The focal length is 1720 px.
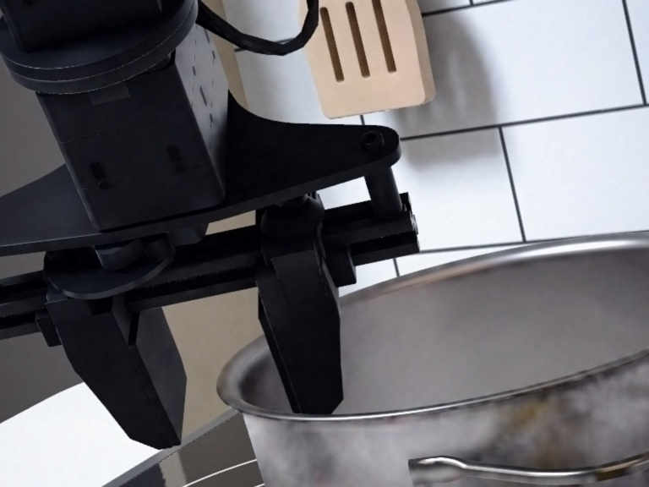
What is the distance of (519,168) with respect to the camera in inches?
20.50

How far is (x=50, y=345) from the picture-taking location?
1.232ft

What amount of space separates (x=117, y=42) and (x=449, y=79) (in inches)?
8.74

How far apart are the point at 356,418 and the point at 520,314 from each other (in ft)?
0.381

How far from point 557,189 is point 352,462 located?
20.0 centimetres

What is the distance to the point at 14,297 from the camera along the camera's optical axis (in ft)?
1.223

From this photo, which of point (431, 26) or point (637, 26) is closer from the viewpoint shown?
point (637, 26)

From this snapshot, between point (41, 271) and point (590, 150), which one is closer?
point (41, 271)

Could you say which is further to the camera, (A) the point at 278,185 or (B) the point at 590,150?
(B) the point at 590,150

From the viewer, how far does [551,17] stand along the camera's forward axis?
50.0 cm

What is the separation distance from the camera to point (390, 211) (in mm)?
361

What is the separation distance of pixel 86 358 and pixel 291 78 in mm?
209

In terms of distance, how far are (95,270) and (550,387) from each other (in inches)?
3.98

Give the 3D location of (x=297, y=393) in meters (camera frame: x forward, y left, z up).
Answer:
(0.381, 0.006, -0.033)

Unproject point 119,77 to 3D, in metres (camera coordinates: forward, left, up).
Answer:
(0.318, 0.038, 0.031)

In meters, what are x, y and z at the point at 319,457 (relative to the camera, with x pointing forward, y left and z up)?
(0.341, 0.001, -0.042)

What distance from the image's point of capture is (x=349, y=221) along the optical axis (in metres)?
0.368

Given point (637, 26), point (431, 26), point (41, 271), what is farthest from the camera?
point (431, 26)

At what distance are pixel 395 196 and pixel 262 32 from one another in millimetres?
214

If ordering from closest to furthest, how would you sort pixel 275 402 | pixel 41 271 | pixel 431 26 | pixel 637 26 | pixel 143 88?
pixel 143 88
pixel 41 271
pixel 275 402
pixel 637 26
pixel 431 26

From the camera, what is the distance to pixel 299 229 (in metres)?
0.359

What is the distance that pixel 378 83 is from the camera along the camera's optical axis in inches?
20.13

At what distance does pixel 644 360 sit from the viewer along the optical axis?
0.326 metres
